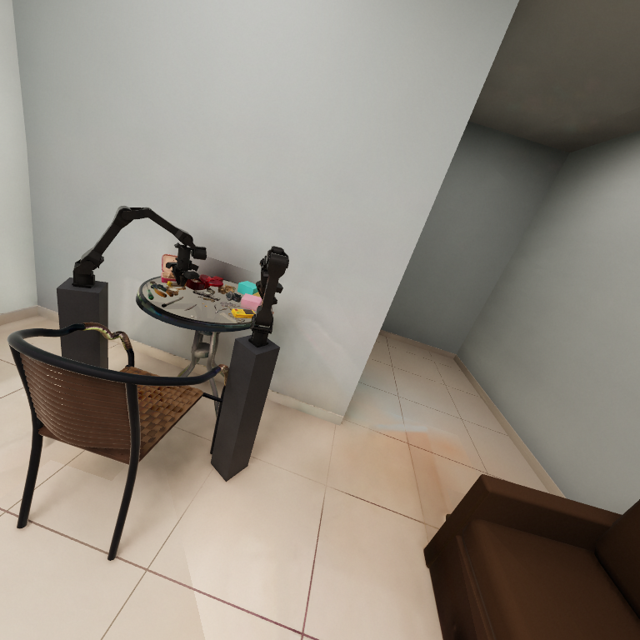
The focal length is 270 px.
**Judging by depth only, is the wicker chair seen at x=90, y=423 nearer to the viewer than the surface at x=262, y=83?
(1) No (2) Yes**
2

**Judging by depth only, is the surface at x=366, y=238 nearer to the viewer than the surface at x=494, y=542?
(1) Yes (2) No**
2

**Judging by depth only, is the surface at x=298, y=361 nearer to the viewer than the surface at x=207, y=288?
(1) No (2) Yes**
1

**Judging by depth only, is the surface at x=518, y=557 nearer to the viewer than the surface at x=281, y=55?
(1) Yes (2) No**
1

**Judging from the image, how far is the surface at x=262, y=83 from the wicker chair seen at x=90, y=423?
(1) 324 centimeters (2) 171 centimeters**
2

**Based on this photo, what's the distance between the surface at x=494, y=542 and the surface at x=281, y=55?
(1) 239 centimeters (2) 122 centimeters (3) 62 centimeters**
1

